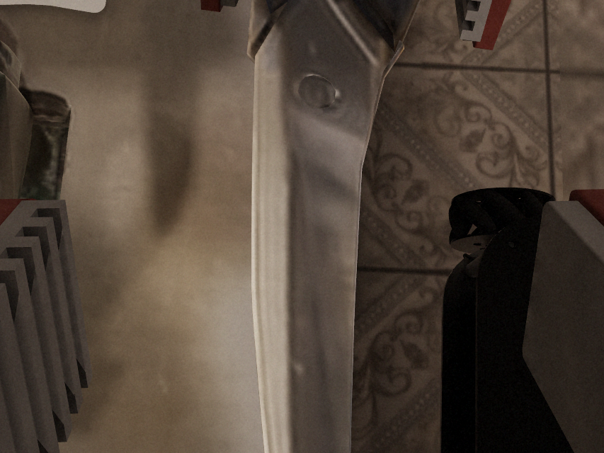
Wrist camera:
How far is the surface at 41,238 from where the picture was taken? ~61 millimeters.
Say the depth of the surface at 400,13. ~140 millimeters.
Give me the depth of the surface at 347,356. ~127 millimeters.
